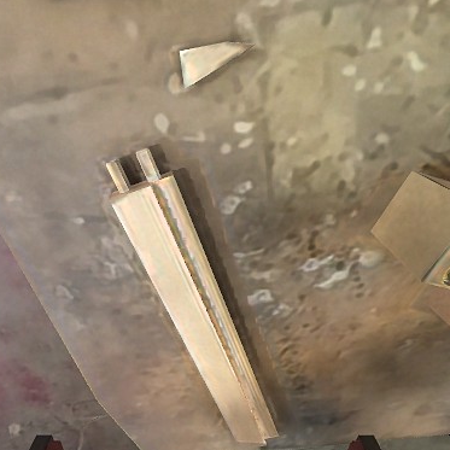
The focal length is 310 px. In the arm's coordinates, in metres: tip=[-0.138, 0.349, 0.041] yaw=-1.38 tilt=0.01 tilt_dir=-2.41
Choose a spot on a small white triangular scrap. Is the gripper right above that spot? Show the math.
Small white triangular scrap: pixel (203, 57)
Where the gripper would land: (200, 252)
Gap right in the picture ~ 0.001 m
Gap up in the picture ~ 0.115 m
Picture right, in the arm's axes = (cos(yaw), sin(yaw)) = (cos(-1.38), sin(-1.38)) = (0.190, -0.982)
Picture up, in the arm's axes = (-sin(yaw), cos(yaw)) = (0.982, 0.190)
Move = gap right * picture right + gap up * picture up = 0.001 * (0.190, -0.982) + 0.115 * (0.982, 0.190) = (0.113, 0.021) m
Target = tip + move = (-0.138, 0.349) + (0.113, 0.021) = (-0.025, 0.370) m
Distance to move = sqrt(0.113**2 + 0.021**2) = 0.115 m
Lined up (within 0.02 m)? 0.115 >= 0.02, so no
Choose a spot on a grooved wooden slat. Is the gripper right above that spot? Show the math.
Grooved wooden slat: pixel (163, 222)
Where the gripper would land: (200, 252)
Gap right in the picture ~ -0.023 m
Gap up in the picture ~ 0.026 m
Picture right, in the arm's axes = (cos(yaw), sin(yaw)) = (cos(-1.38), sin(-1.38)) = (0.190, -0.982)
Picture up, in the arm's axes = (-sin(yaw), cos(yaw)) = (0.982, 0.190)
Move = gap right * picture right + gap up * picture up = -0.023 * (0.190, -0.982) + 0.026 * (0.982, 0.190) = (0.021, 0.028) m
Target = tip + move = (-0.138, 0.349) + (0.021, 0.028) = (-0.117, 0.377) m
Distance to move = sqrt(0.021**2 + 0.028**2) = 0.035 m
Lined up (within 0.02 m)? 0.035 >= 0.02, so no
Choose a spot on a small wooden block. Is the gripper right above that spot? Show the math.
Small wooden block: pixel (427, 215)
Where the gripper would land: (200, 252)
Gap right in the picture ~ 0.127 m
Gap up in the picture ~ 0.037 m
Picture right, in the arm's axes = (cos(yaw), sin(yaw)) = (cos(-1.38), sin(-1.38)) = (0.190, -0.982)
Picture up, in the arm's axes = (-sin(yaw), cos(yaw)) = (0.982, 0.190)
Move = gap right * picture right + gap up * picture up = 0.127 * (0.190, -0.982) + 0.037 * (0.982, 0.190) = (0.060, -0.118) m
Target = tip + move = (-0.138, 0.349) + (0.060, -0.118) = (-0.078, 0.231) m
Distance to move = sqrt(0.060**2 + (-0.118)**2) = 0.132 m
Lined up (within 0.02 m)? 0.132 >= 0.02, so no
